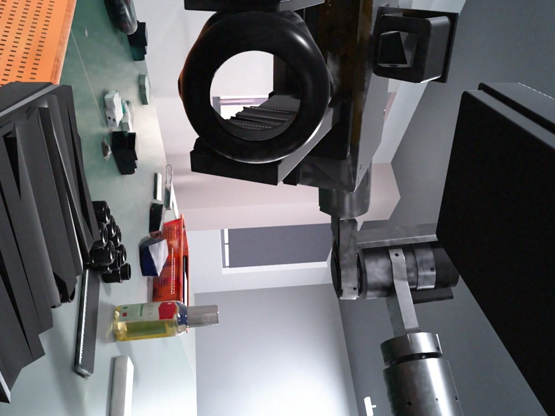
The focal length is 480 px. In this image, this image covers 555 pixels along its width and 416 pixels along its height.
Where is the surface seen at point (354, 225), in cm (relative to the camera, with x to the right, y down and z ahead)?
(7.8, 1.8, 48.3)

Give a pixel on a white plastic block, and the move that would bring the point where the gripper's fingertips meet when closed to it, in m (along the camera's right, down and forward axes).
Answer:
(116, 108), offset (-0.334, -0.200, 0.912)

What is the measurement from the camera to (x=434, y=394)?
43.9cm

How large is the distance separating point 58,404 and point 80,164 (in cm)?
65.6

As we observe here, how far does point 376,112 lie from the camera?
25.8 cm

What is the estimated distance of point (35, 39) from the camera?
410mm

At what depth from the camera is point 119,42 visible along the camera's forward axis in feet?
3.827

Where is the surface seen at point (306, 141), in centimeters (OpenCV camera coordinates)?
(0.8, -1.8, 12.7)

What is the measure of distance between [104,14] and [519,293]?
1120 millimetres

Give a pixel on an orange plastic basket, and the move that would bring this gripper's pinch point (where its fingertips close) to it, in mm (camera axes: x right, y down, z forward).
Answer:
(49, 63), offset (-190, -115, 318)

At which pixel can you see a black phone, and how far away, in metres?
(92, 284), 0.770 metres

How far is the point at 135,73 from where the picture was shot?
1.383 meters

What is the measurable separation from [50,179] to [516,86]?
70 millimetres

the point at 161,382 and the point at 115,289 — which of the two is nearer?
the point at 115,289

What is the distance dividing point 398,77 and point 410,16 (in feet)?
0.091

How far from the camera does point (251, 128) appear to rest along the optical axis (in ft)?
0.519

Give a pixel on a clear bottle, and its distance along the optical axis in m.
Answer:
(163, 324), 0.947 m

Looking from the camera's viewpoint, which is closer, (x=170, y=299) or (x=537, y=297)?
(x=537, y=297)

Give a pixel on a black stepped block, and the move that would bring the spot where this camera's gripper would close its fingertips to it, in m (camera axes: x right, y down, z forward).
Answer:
[140, 36], offset (-0.366, -0.454, 1.199)

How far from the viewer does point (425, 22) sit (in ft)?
0.583

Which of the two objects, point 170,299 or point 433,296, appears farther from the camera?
point 170,299

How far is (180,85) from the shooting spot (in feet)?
0.414
